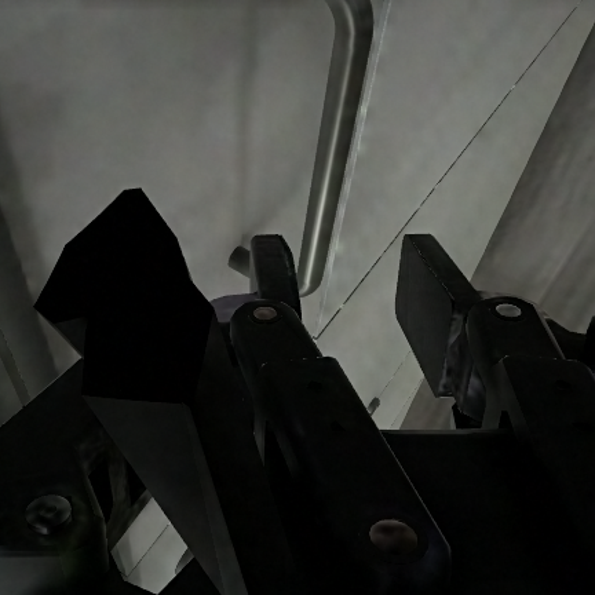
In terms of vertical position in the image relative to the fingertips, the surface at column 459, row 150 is further up.
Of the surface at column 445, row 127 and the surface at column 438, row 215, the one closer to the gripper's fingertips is the surface at column 445, row 127.
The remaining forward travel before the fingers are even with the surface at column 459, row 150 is 11.8 inches.
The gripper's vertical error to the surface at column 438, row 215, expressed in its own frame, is 4.4 inches down.
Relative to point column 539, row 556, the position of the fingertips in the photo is higher.
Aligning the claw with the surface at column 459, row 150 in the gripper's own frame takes 5.1 inches right and 2.1 inches down.
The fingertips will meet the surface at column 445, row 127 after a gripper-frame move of 3.9 inches right, 0.9 inches down and 9.3 inches forward.
